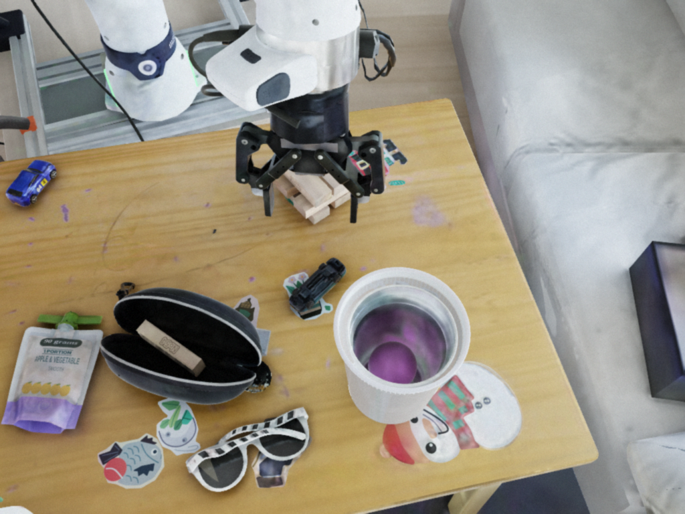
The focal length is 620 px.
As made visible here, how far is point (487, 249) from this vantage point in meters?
0.73

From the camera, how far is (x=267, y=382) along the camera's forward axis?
62.7 cm

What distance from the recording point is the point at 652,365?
4.116 ft

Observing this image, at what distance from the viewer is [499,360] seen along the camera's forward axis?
66.1 centimetres

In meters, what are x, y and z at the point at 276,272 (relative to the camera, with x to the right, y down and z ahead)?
(-0.076, 0.018, 0.714)

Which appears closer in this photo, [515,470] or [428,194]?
[515,470]

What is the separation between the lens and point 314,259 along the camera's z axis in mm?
724

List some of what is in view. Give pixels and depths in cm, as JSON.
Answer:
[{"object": "black toy car", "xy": [324, 274], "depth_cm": 68.8}, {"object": "white sunglasses", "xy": [222, 475], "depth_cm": 58.2}, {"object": "package", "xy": [46, 370], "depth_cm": 62.3}, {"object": "blue toy car", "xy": [35, 177], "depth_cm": 75.3}, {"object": "wooden block", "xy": [152, 334], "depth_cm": 63.2}, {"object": "black container", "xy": [162, 305], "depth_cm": 65.6}]

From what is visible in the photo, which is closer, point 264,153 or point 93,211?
point 93,211

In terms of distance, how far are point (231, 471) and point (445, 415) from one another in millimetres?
219

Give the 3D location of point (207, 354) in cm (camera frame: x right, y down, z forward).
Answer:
(-14.2, 10.3, 65.1)

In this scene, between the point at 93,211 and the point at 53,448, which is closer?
the point at 53,448

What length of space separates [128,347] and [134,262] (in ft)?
0.36

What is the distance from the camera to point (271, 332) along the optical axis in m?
0.67

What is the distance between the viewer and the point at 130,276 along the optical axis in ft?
2.32

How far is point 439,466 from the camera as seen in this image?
0.60 metres

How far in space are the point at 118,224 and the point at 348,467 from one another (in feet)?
1.30

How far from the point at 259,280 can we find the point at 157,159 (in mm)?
229
